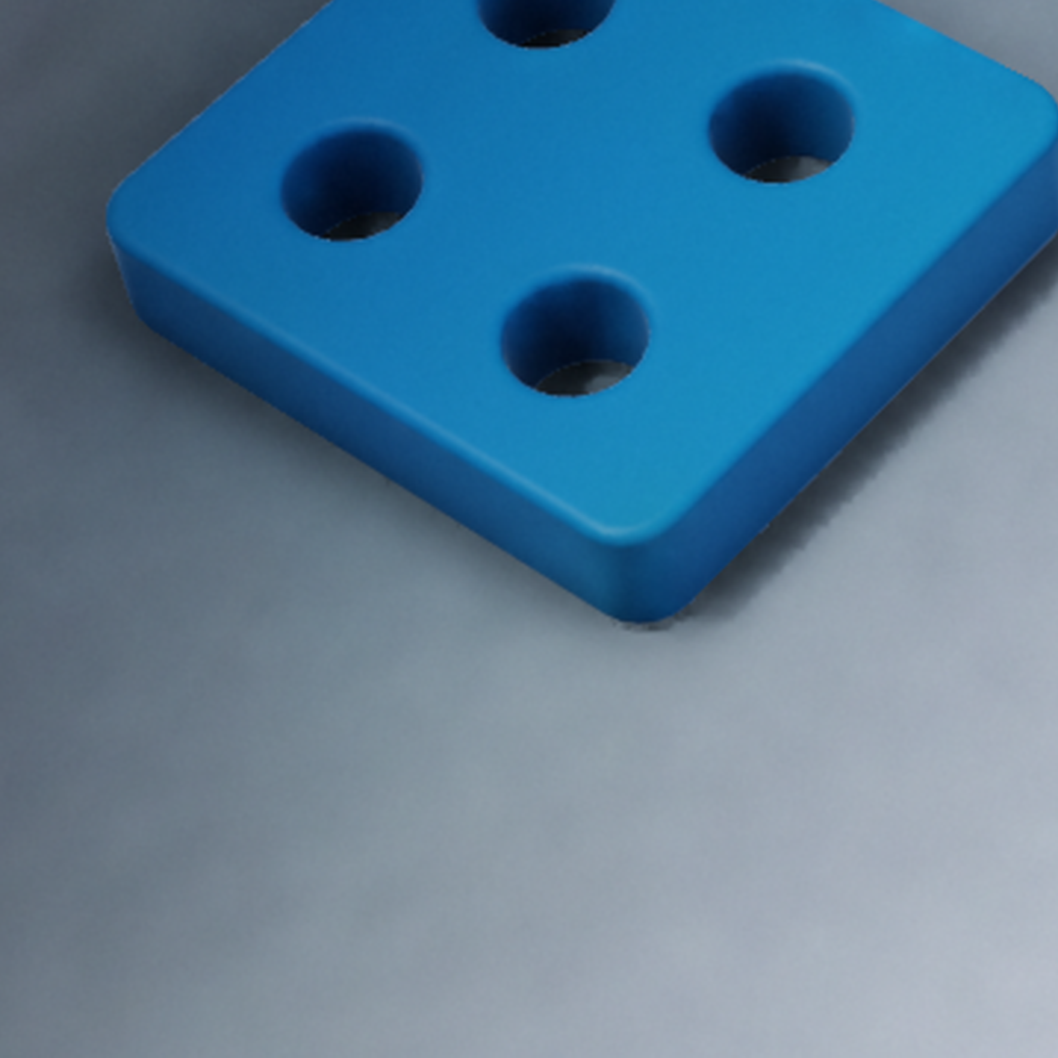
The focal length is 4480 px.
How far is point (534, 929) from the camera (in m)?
0.269
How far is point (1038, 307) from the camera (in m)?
0.292
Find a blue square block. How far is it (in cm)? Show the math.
Location: (732, 358)
Endpoints: (303, 24), (895, 395)
Size in the image = √((895 − 303)² + (395 − 24)²) = 699 px
Real size ≈ 4.8 cm
Depth = focal length × real size / size in the image = 4480 × 4.8 / 699 = 30.8 cm
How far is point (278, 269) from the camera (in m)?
0.291
